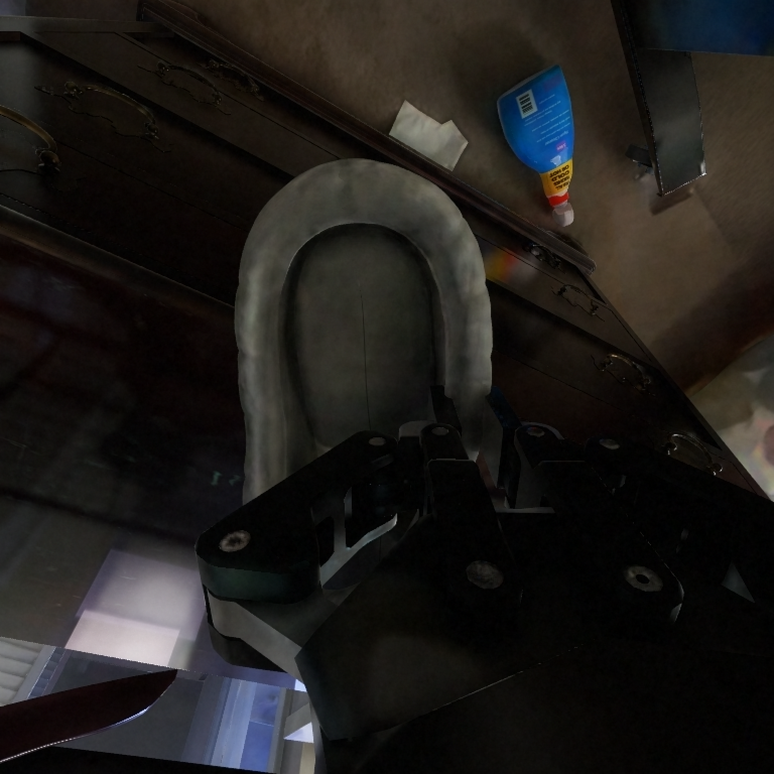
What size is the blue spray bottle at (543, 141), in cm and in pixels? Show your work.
True size ≈ 20.9 cm
Edge pixels: (526, 78), (559, 196)
Size in the image = sqrt((559 - 526)^2 + (196 - 78)^2) = 123 px
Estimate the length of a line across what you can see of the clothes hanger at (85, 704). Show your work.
True size ≈ 2.2 cm
Edge pixels: (80, 687), (94, 734)
Size in the image = sqrt((94 - 80)^2 + (734 - 687)^2) = 49 px
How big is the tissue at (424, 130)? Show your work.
True size ≈ 14.3 cm
Edge pixels: (397, 115), (462, 151)
Size in the image = sqrt((462 - 397)^2 + (151 - 115)^2) = 74 px
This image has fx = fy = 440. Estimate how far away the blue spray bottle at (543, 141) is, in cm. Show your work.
Depth = focal length * true size / size in the image = 440 * 20.9 / 123 = 74.8 cm
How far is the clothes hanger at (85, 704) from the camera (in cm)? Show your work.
Depth = focal length * true size / size in the image = 440 * 2.2 / 49 = 19.8 cm
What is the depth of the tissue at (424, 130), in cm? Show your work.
Depth = focal length * true size / size in the image = 440 * 14.3 / 74 = 85.0 cm
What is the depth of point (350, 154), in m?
0.66
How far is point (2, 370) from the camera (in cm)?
23.6
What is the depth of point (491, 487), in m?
0.29
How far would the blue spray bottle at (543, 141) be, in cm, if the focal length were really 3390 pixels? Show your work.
Depth = focal length * true size / size in the image = 3390 * 20.9 / 123 = 576.0 cm
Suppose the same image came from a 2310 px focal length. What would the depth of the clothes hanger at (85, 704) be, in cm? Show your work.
Depth = focal length * true size / size in the image = 2310 * 2.2 / 49 = 103.7 cm
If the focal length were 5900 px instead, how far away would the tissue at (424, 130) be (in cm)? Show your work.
Depth = focal length * true size / size in the image = 5900 * 14.3 / 74 = 1140.1 cm
